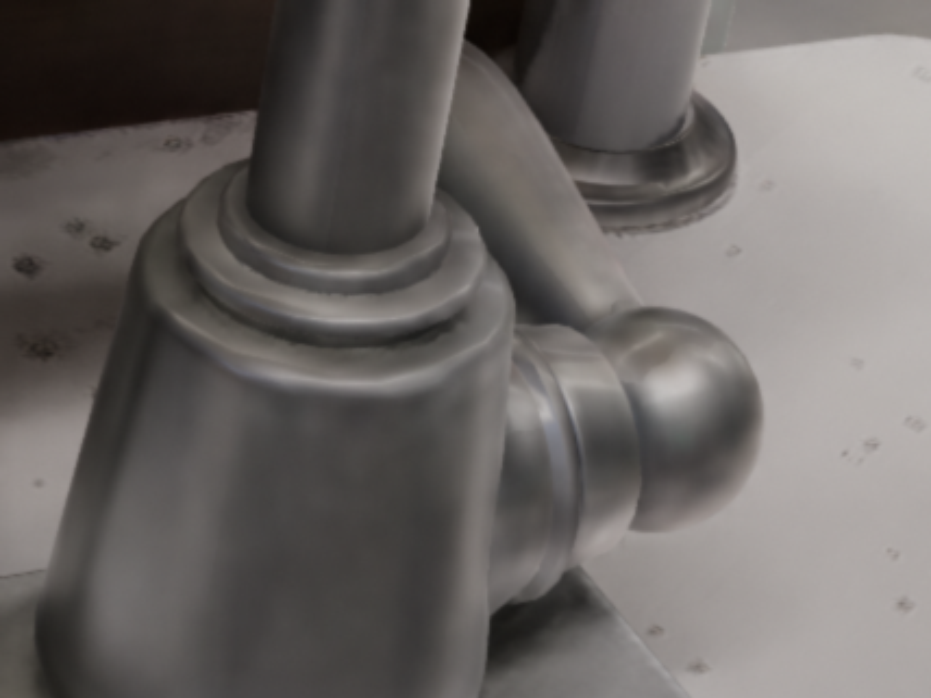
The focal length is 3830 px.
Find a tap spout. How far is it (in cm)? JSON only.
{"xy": [364, 151], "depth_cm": 36.2}
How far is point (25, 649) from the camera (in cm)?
40.3
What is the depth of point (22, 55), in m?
0.51
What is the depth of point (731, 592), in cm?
46.6
